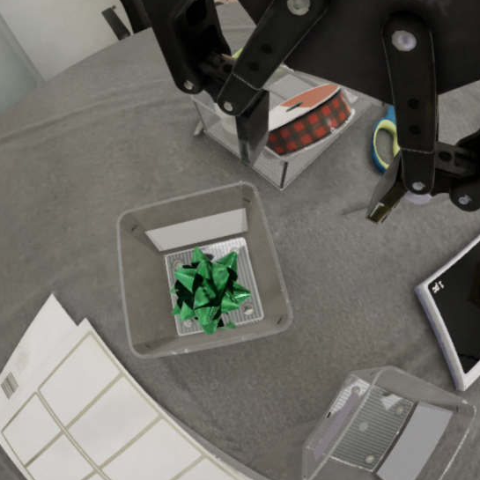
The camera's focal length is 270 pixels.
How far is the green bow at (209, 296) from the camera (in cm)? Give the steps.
True size ≈ 5.4 cm
Opposite edges: (201, 327), (219, 259)
Size in the image = √((219 - 201)² + (327 - 259)²) = 70 px
Depth = focal length × true size / size in the image = 270 × 5.4 / 70 = 20.8 cm
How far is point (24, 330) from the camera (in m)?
0.223
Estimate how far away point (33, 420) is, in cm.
18.1
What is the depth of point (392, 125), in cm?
27.6
